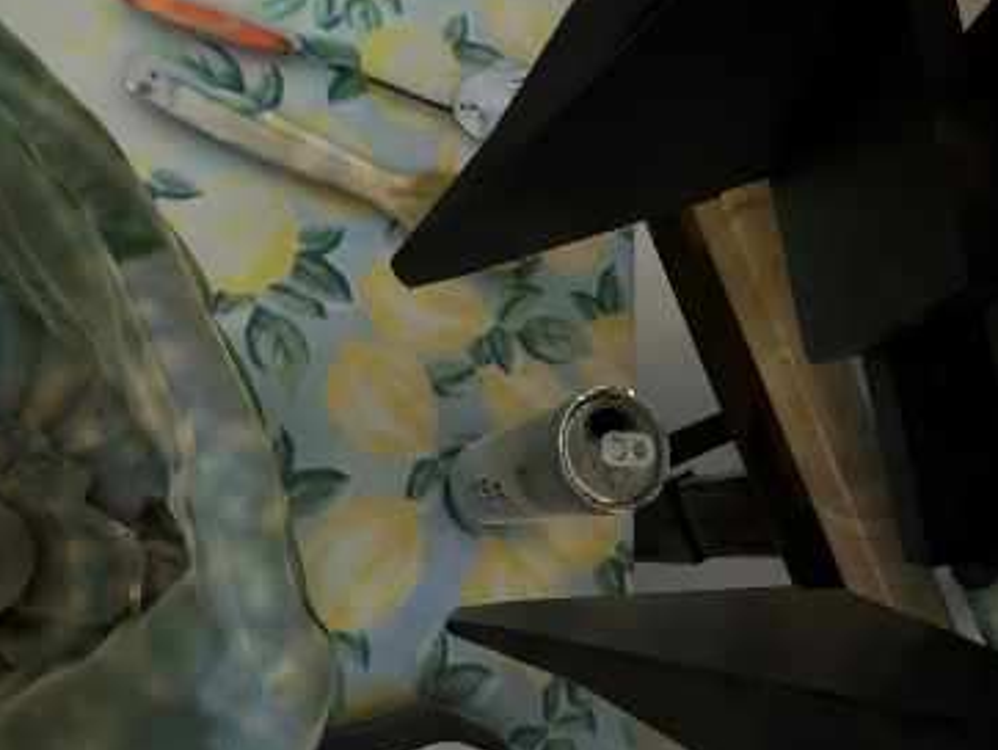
The real-world width of the silver can located at (599, 459) is close to 5.2 cm.
For the crumpled waste located at (81, 539) versus the wooden slotted utensil located at (164, 78), closer to the camera is the crumpled waste.
